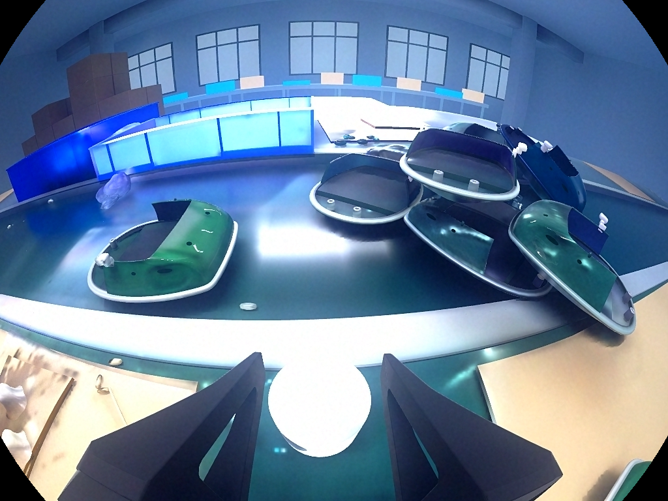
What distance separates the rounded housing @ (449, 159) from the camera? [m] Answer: approx. 0.300 m
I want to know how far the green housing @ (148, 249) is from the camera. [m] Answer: approx. 0.242 m
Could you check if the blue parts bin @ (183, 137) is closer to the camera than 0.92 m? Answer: yes
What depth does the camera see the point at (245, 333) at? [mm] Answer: approx. 177 mm
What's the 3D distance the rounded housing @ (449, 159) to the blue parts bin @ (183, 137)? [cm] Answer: approx. 50.6 cm
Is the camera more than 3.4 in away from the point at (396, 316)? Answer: yes
